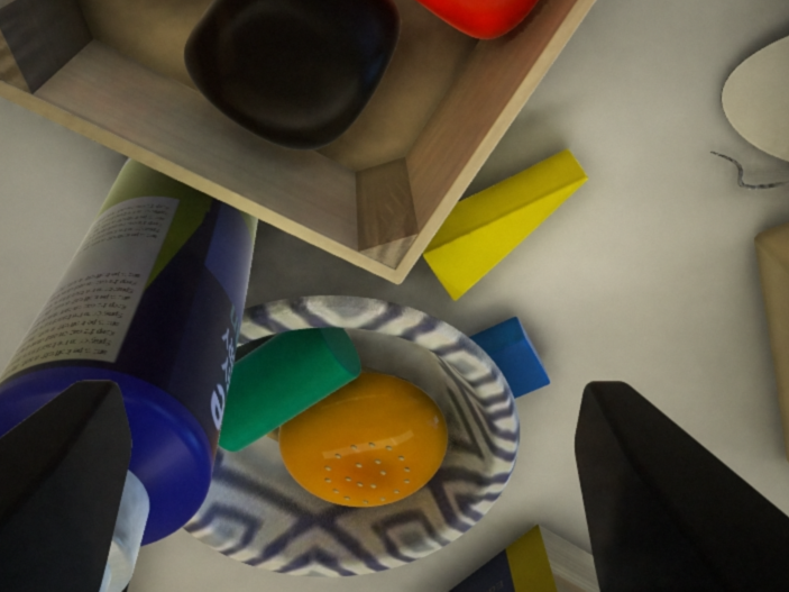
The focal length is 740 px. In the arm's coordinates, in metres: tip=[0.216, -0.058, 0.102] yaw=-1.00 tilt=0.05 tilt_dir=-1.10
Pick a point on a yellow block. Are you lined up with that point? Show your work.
Yellow block: pixel (499, 221)
Where the gripper would land: (343, 68)
Error right in the picture ~ 0.052 m
Error up in the picture ~ -0.060 m
Picture right, in the arm's axes = (cos(yaw), sin(yaw)) = (cos(-1.00), sin(-1.00)) = (0.540, -0.841)
Picture up, in the arm's axes = (-sin(yaw), cos(yaw)) = (0.841, 0.540)
Move = error right * picture right + error up * picture up = 0.052 * (0.540, -0.841) + (-0.060) * (0.841, 0.540) = (-0.022, -0.076) m
New position = tip + move = (0.216, -0.058) + (-0.022, -0.076) = (0.194, -0.134) m
Distance to move = sqrt((-0.022)**2 + (-0.076)**2) = 0.079 m
Lined up (within 0.02 m)? 0.079 >= 0.02, so no
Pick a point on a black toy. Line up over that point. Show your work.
Black toy: pixel (290, 71)
Where the gripper would land: (343, 68)
Error right in the picture ~ -0.014 m
Error up in the picture ~ 0.000 m
Picture right, in the arm's axes = (cos(yaw), sin(yaw)) = (cos(-1.00), sin(-1.00)) = (0.540, -0.841)
Picture up, in the arm's axes = (-sin(yaw), cos(yaw)) = (0.841, 0.540)
Move = error right * picture right + error up * picture up = -0.014 * (0.540, -0.841) + 0.000 * (0.841, 0.540) = (-0.008, 0.012) m
New position = tip + move = (0.216, -0.058) + (-0.008, 0.012) = (0.208, -0.046) m
Distance to move = sqrt((-0.008)**2 + 0.012**2) = 0.014 m
Lined up before the move (within 0.02 m)? 0.014 < 0.02, so yes
